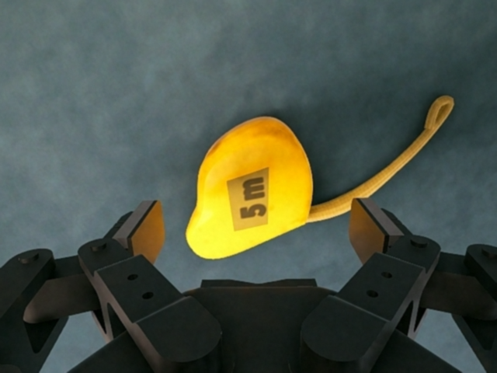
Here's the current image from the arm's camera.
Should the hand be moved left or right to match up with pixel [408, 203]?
The lateral correction needed for pixel [408, 203] is to the right.
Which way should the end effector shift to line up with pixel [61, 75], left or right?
For alignment with pixel [61, 75], the direction of travel is left.
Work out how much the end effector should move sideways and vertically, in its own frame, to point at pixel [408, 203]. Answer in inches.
To line the gripper up with pixel [408, 203] in its own frame, it should move 4.3 in to the right and 1.0 in down.
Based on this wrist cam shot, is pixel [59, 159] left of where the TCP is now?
yes
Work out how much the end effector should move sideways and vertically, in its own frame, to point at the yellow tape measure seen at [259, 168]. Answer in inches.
The sideways and vertical offset from the gripper's axis to the yellow tape measure seen at [259, 168] is 0.1 in to the right and 0.4 in up.
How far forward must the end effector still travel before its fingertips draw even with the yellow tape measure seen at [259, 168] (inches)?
For the fingertips to be even with the yellow tape measure seen at [259, 168], the arm must advance 1.4 in.
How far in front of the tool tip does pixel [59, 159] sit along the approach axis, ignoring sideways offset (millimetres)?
Along the tool axis, pixel [59, 159] sits beyond the tool tip by 69 mm.
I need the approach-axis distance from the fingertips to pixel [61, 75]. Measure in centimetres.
Along the tool axis, pixel [61, 75] sits beyond the tool tip by 6.9 cm.
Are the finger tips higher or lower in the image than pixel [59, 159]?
The finger tips are lower in the image.
